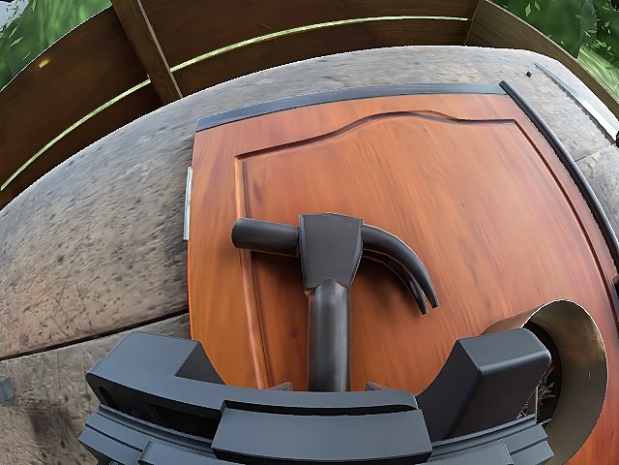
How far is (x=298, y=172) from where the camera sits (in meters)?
0.228

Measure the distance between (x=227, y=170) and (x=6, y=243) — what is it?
1.492ft

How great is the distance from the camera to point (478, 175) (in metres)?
0.215

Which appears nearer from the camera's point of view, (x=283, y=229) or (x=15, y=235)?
(x=283, y=229)

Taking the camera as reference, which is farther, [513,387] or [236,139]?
[236,139]

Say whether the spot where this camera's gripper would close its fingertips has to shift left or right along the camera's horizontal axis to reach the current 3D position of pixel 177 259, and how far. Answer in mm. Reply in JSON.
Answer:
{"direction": "left", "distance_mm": 127}

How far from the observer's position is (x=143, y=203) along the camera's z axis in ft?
0.820

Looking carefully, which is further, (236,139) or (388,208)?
(236,139)

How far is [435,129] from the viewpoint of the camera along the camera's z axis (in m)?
0.244

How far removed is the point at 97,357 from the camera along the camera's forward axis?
0.179m

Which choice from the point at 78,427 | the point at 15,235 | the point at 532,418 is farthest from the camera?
the point at 15,235

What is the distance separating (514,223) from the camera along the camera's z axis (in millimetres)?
191

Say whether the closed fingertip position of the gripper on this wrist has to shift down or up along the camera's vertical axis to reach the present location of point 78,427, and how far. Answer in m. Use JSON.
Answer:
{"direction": "down", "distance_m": 0.100}

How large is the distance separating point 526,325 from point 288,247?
18.9cm

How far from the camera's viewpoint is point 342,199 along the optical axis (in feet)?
0.697

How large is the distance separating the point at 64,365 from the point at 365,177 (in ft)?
1.166

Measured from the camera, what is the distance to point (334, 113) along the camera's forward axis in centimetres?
26.1

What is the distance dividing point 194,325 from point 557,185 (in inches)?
14.92

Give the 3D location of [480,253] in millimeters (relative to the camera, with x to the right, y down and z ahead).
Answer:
(133, 16, 182)

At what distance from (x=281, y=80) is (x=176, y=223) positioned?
0.238 m

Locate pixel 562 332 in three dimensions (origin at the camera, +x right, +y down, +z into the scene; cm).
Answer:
(18.9, 7.5, 12.9)

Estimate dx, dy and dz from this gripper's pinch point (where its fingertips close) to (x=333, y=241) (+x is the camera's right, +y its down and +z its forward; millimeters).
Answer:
(3, -84, 28)

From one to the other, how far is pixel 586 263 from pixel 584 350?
0.108 metres

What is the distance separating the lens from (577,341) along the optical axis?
115 millimetres

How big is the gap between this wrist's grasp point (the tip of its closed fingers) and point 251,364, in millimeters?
54

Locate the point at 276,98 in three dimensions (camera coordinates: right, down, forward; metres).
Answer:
(-0.042, -0.168, 0.310)

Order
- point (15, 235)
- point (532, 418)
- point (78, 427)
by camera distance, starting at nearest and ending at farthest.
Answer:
point (532, 418) < point (78, 427) < point (15, 235)
